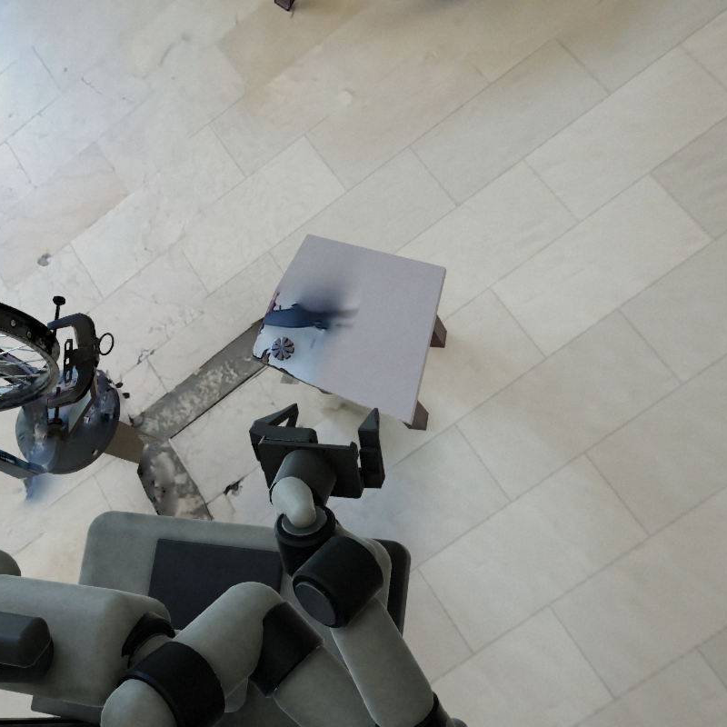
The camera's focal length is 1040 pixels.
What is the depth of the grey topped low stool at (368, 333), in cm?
156.0
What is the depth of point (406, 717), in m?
0.934
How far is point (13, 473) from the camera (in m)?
1.653
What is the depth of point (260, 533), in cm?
147.9
